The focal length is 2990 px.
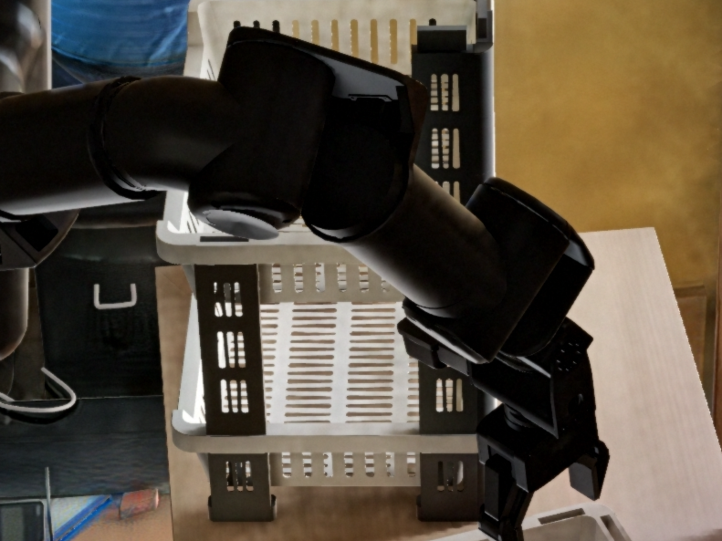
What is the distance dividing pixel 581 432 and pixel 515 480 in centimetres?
6.3

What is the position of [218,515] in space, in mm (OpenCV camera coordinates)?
(-127, 219, 2660)

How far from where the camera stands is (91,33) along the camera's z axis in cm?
311.7

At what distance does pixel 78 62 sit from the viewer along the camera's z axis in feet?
10.33

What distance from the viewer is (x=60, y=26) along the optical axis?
10.282 feet

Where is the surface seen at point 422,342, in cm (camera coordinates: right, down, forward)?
(4.8, 5.6, 232.6)

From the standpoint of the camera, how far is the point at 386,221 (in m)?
1.99

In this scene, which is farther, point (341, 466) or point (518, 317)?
point (341, 466)

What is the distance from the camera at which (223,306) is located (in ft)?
8.28

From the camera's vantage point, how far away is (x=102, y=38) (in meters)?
3.12

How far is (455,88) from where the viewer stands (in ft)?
9.23

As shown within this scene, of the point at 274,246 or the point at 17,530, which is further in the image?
the point at 17,530

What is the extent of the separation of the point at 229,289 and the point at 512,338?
0.40m

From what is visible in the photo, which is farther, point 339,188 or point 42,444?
point 42,444

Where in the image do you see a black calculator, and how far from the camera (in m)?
[26,517], 3.198 m

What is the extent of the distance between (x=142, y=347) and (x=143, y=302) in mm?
64

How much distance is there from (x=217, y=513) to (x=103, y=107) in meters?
0.74

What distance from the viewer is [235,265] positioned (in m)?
2.50

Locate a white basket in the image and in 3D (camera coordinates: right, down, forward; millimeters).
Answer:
(434,454), at (65, 161, 2611)
